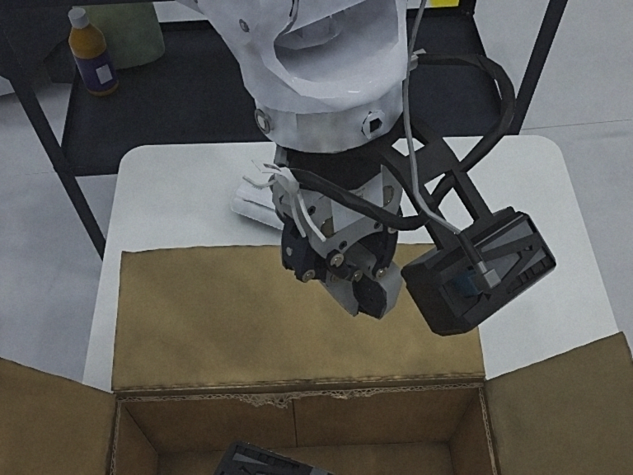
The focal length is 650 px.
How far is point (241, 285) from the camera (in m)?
0.557
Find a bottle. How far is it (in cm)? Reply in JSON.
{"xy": [100, 61], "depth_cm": 119.3}
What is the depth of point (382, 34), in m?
0.320
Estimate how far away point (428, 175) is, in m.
0.315
